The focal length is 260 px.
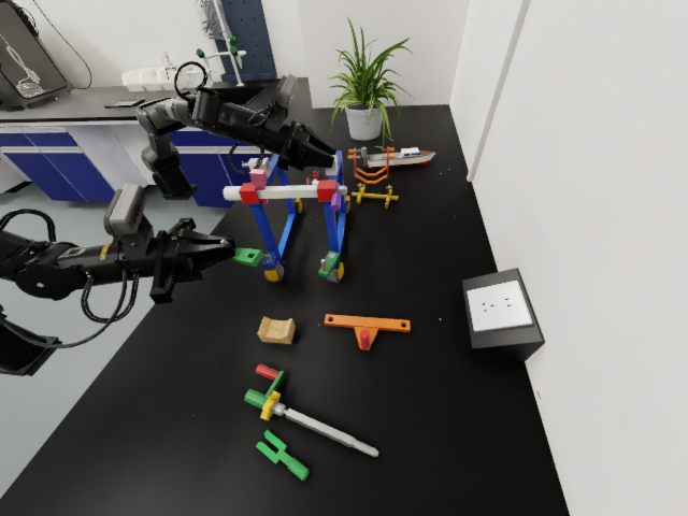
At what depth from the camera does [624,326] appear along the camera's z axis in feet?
0.86

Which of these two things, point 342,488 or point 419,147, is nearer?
point 342,488

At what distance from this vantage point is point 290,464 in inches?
13.82

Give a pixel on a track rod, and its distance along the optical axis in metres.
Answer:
(366, 332), 0.440 metres

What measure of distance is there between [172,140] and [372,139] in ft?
4.53

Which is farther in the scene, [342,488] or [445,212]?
[445,212]

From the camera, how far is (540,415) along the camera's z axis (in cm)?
38.0

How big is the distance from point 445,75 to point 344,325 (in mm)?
1336

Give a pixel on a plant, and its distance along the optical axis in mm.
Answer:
[369, 122], 1027 mm

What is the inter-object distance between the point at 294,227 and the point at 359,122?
0.58 m

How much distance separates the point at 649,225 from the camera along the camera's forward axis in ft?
0.80

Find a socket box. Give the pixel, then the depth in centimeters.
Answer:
(495, 307), 44.8 centimeters

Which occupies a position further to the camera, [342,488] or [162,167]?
[162,167]

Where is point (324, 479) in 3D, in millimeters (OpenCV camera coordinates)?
(-27, 298, 348)

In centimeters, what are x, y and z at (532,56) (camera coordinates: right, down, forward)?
(36.0, -38.4, 49.4)

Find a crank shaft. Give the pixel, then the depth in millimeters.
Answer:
(254, 397), 396 millimeters

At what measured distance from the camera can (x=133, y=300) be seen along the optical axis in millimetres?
356

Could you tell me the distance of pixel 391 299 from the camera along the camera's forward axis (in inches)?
21.17

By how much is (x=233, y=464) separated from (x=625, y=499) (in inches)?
17.49

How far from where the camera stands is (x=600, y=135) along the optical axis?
1.023 ft

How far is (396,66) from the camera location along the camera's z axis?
4.076 ft
